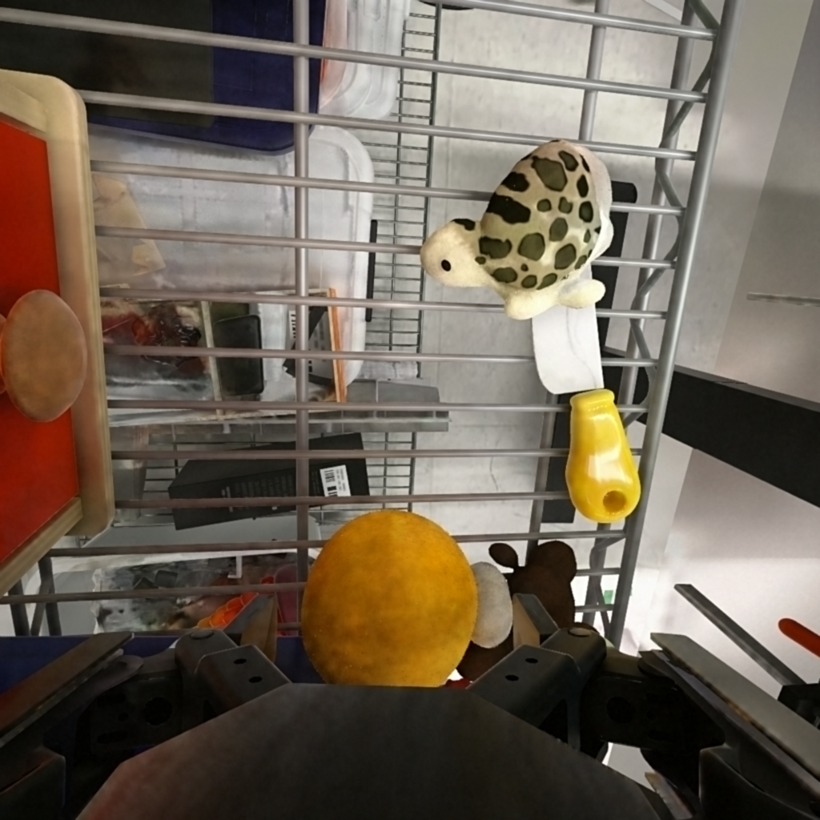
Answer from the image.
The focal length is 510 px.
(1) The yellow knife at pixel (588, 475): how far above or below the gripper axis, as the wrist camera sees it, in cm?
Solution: 4.7 centimetres up
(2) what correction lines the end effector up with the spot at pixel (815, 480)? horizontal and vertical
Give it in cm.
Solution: 35.9 centimetres right, 2.8 centimetres up
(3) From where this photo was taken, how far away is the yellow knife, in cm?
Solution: 20.3 centimetres
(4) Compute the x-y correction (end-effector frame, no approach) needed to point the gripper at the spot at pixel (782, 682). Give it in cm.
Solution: 26.7 centimetres right, 10.8 centimetres down
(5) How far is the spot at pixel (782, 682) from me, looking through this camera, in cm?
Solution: 35.7 centimetres
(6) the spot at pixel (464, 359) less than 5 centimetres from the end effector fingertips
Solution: No
